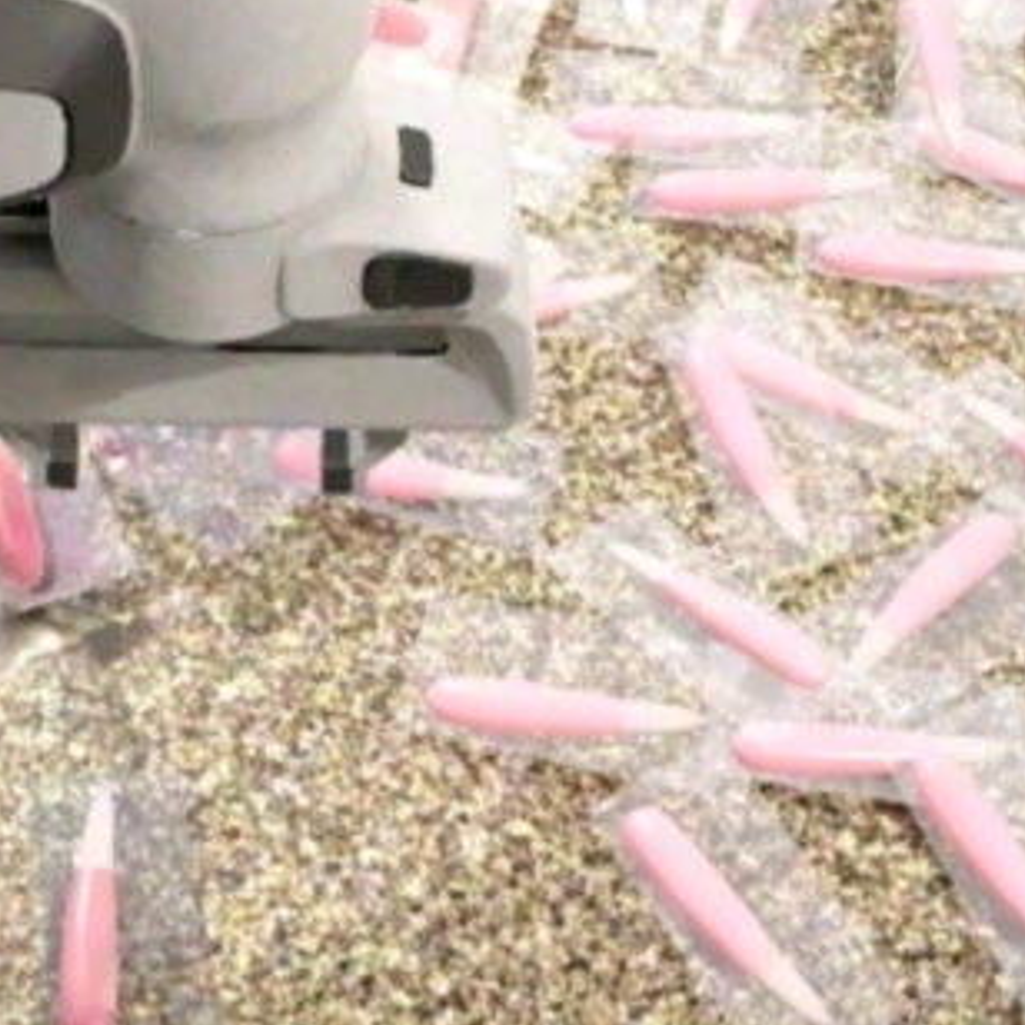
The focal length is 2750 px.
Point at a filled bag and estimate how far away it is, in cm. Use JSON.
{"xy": [138, 836], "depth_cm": 96.0}
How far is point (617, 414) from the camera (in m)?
1.099
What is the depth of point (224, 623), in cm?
103.2
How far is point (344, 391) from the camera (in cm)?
81.7
